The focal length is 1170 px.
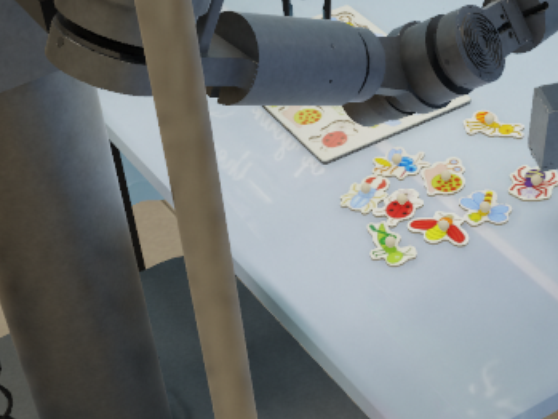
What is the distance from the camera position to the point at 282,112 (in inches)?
59.22

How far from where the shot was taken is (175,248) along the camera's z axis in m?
2.466

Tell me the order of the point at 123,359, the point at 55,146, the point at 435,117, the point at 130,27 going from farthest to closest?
the point at 435,117, the point at 123,359, the point at 55,146, the point at 130,27

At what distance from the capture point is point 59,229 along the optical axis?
120.7 centimetres

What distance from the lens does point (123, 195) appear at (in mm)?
1910

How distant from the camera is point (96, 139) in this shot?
3.922 feet

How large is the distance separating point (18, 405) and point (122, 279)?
390 mm

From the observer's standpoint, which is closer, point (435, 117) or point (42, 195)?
point (42, 195)

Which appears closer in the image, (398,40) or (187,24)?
(187,24)

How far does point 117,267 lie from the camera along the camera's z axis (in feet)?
4.223

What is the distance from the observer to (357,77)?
2.901 feet

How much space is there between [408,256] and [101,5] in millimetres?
639

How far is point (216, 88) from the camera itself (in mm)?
849

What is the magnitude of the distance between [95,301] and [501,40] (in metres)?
0.553

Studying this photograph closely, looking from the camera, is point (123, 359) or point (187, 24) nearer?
point (187, 24)

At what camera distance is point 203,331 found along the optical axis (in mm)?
570

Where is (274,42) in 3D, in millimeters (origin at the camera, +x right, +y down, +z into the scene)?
(-3, -117, 821)

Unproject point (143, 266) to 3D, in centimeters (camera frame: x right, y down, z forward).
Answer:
(-23.0, 9.6, 201.2)

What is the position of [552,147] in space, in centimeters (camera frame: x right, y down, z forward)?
(28.4, -6.4, 120.6)

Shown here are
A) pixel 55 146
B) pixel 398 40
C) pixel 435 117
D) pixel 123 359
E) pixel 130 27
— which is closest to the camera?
pixel 130 27

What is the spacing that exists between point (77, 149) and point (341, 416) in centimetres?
55.8

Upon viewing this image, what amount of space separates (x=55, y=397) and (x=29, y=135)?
37.4 centimetres

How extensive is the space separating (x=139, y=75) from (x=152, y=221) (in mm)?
1821
